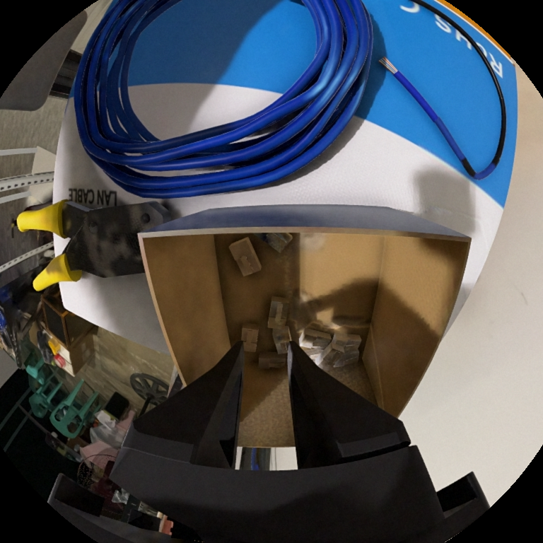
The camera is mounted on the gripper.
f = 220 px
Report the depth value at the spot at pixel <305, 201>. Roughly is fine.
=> 13 cm.
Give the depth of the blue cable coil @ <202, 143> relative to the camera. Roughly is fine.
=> 10 cm.
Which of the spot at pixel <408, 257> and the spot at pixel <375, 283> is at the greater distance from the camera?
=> The spot at pixel <375, 283>.
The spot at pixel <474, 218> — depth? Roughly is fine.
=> 12 cm.
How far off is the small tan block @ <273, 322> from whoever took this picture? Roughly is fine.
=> 15 cm.
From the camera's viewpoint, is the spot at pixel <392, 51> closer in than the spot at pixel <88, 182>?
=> Yes.
